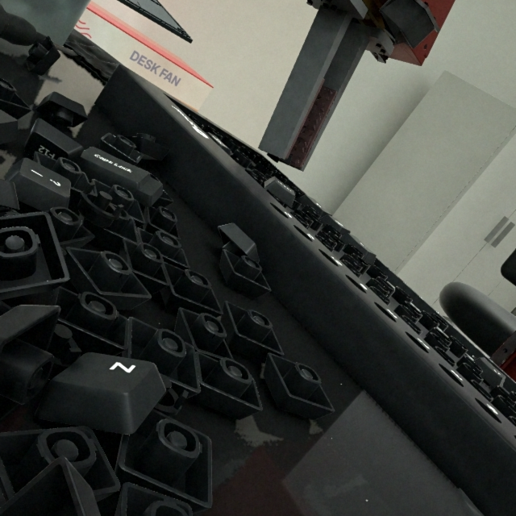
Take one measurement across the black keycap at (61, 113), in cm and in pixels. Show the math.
Actual span ≈ 1.2 cm
Opposite edges: (56, 124), (69, 99)
Span in pixels = sqrt((69 - 56)^2 + (124 - 99)^2) = 28 px
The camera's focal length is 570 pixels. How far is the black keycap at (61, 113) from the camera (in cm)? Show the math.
Depth = focal length * actual span / span in pixels = 570 * 1.2 / 28 = 24.4 cm
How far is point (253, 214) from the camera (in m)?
0.237
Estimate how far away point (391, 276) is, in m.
0.347
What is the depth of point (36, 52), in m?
0.278
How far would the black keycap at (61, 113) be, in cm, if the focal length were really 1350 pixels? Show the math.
Depth = focal length * actual span / span in pixels = 1350 * 1.2 / 28 = 57.9 cm
